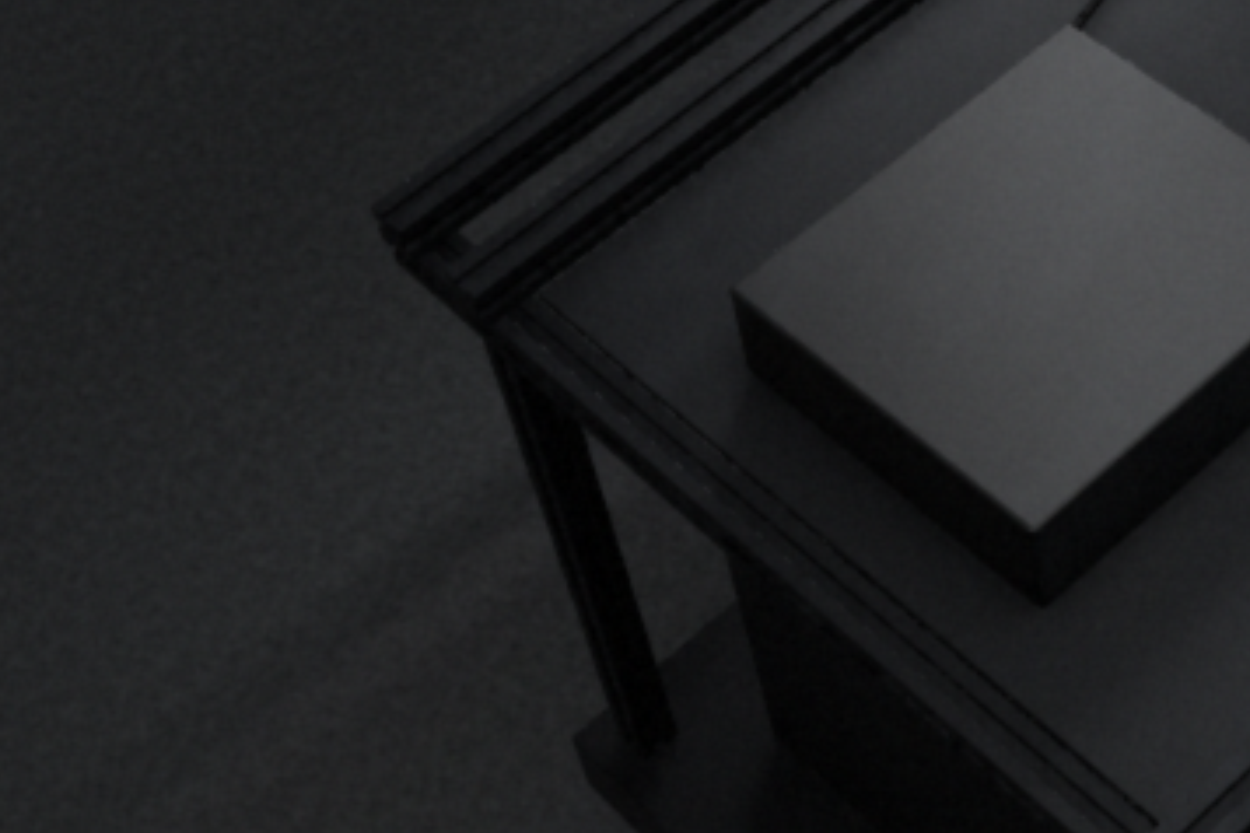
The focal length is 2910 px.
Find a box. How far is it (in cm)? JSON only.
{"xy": [957, 365], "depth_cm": 149.0}
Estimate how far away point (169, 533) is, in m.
2.499
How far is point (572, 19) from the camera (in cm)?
285.6
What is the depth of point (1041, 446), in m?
1.449
